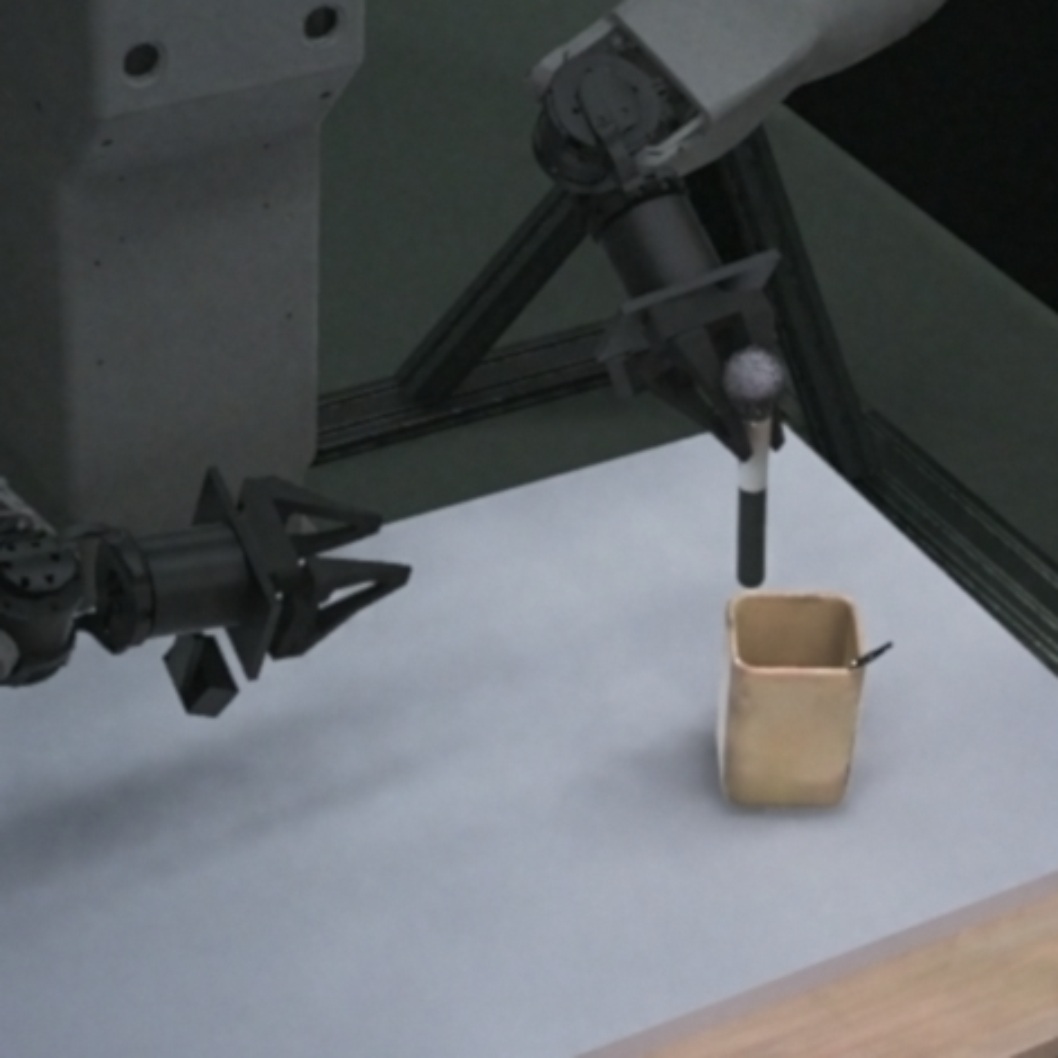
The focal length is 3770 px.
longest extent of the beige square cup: 0.4ft.
